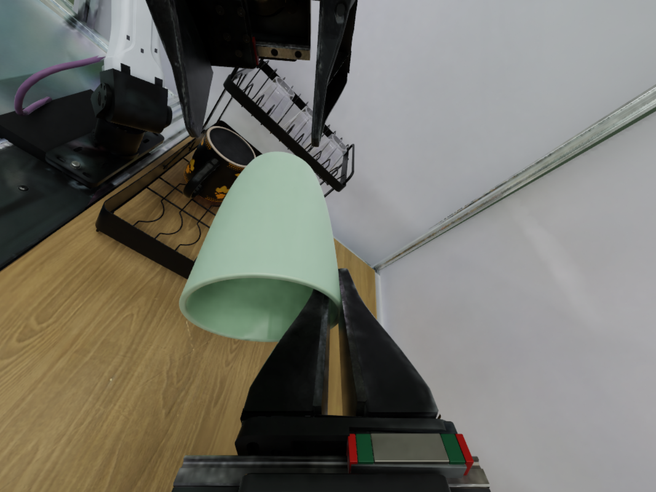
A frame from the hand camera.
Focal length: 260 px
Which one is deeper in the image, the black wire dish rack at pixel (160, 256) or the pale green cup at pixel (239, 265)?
The black wire dish rack lies farther out.
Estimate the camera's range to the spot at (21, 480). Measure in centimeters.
I'd estimate 24.6 cm.
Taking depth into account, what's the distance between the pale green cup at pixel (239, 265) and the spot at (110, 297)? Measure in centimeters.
My estimate is 38.6 cm.
